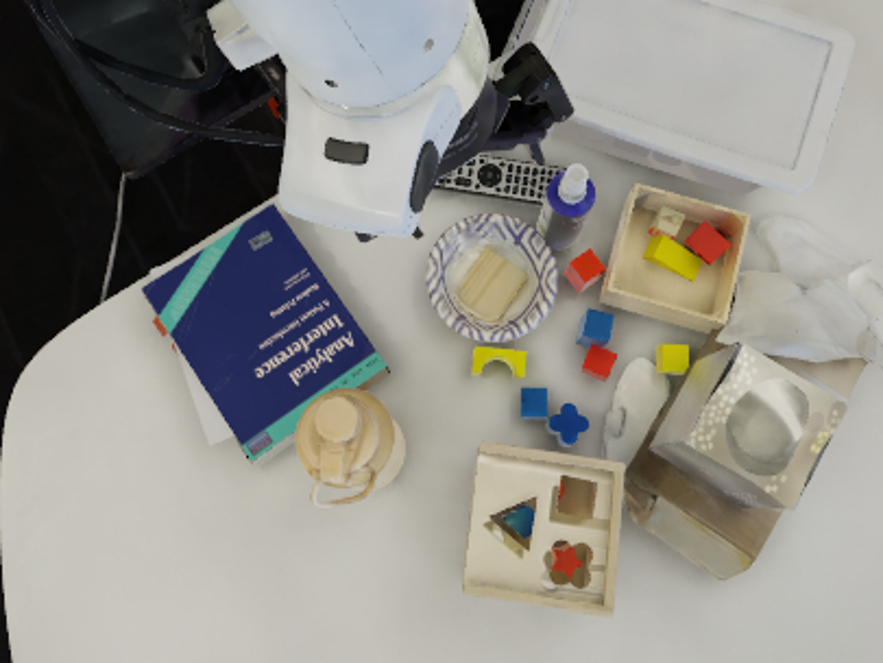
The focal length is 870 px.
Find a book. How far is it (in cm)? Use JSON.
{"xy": [288, 343], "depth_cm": 97.3}
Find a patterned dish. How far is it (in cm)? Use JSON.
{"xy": [517, 236], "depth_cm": 101.2}
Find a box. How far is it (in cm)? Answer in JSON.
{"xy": [755, 443], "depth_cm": 78.3}
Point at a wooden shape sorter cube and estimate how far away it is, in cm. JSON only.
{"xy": [585, 504], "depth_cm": 94.3}
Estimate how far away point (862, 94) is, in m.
1.06
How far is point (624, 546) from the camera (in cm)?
93.6
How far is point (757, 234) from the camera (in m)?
1.02
